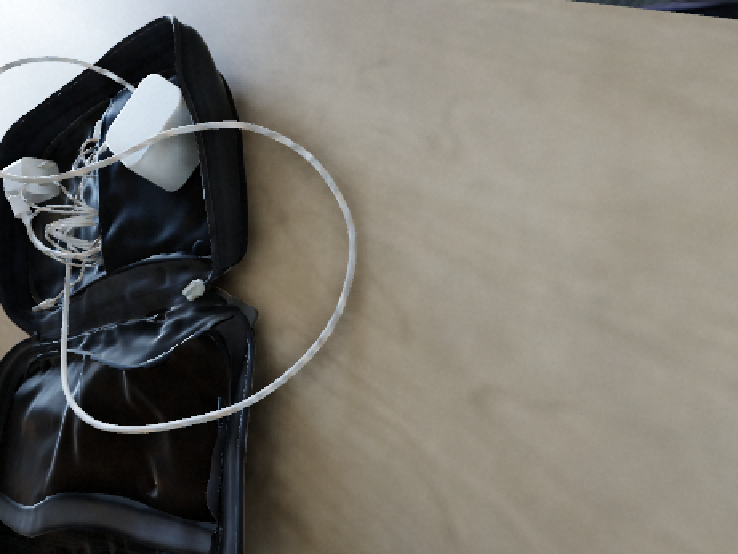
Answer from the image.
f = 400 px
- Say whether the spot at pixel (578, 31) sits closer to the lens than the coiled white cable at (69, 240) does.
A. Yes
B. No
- A
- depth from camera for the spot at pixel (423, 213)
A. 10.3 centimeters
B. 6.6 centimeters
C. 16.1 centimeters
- C
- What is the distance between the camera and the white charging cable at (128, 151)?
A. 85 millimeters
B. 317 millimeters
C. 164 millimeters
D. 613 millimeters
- C
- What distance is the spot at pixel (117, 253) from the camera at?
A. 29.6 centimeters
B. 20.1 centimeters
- B
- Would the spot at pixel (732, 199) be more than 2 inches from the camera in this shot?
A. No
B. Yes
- B
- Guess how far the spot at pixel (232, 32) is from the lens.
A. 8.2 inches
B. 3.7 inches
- A
